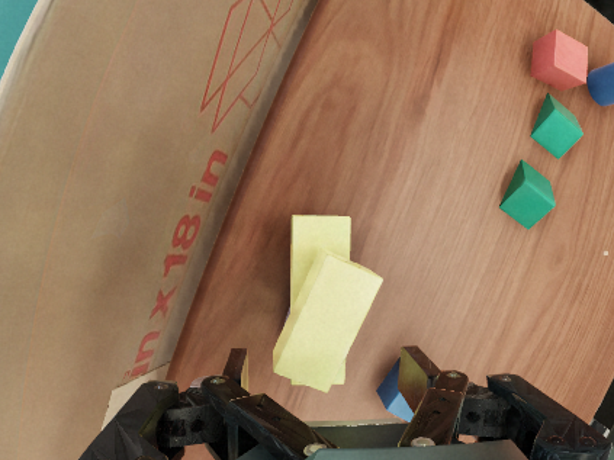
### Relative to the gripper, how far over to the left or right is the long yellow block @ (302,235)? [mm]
left 9 mm

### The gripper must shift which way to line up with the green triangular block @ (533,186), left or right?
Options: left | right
right

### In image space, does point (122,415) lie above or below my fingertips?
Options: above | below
below

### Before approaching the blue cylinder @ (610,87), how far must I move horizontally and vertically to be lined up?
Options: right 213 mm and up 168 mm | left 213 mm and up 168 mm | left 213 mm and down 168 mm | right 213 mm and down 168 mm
right 213 mm and up 168 mm

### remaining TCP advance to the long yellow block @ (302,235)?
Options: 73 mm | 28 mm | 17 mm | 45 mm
28 mm

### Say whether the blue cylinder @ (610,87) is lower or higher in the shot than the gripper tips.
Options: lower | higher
higher

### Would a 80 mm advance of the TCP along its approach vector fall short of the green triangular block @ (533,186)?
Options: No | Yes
No

